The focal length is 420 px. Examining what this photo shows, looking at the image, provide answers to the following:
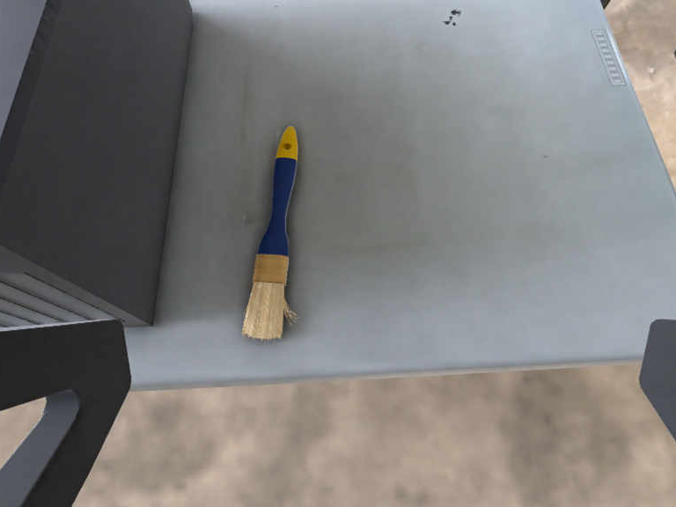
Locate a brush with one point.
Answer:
(265, 299)

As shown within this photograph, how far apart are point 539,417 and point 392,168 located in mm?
840

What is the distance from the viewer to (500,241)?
353 millimetres

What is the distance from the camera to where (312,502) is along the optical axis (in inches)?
35.46

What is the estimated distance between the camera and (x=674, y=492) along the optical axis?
0.889 m

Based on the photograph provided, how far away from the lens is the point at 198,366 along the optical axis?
317 millimetres

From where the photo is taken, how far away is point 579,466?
0.913 meters

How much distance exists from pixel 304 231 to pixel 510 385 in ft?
2.725

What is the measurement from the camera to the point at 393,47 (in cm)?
44.1

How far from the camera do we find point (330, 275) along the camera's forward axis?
1.127 ft

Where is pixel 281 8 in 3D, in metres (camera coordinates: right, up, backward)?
(-0.063, 0.272, -0.465)

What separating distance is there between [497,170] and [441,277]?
0.397ft

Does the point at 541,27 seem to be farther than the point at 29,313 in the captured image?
Yes

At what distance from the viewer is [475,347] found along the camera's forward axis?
319mm

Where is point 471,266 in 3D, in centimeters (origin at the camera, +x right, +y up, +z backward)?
(11.1, -1.1, -34.5)

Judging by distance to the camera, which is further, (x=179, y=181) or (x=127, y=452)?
(x=127, y=452)

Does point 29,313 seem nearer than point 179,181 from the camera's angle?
Yes

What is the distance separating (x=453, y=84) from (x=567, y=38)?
5.70 inches
